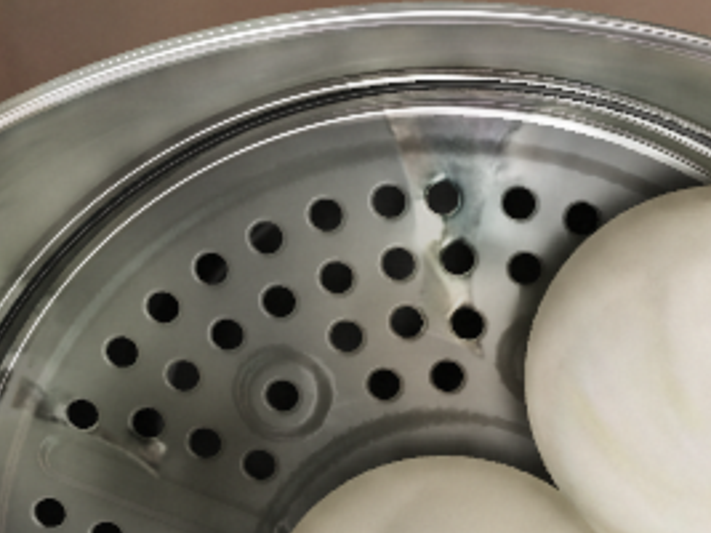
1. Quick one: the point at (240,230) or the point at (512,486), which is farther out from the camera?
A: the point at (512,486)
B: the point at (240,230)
B
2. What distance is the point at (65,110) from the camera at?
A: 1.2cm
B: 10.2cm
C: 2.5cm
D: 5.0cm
B
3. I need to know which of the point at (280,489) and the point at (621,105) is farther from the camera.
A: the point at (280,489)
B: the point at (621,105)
A
